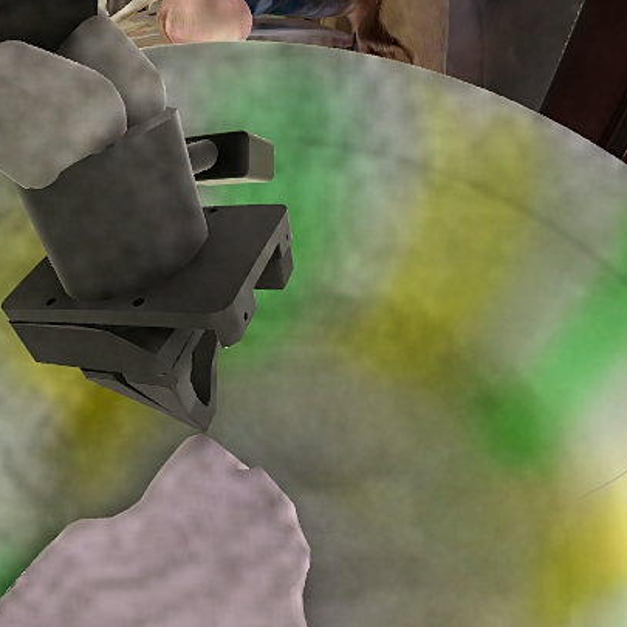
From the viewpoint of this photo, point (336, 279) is 315 millimeters away.
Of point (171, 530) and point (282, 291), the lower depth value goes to point (171, 530).
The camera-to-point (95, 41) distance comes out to 108 millimeters.
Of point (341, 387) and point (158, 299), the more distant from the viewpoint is point (341, 387).
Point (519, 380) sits 282 millimeters from the camera.
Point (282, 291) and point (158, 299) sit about 190 millimeters from each other.
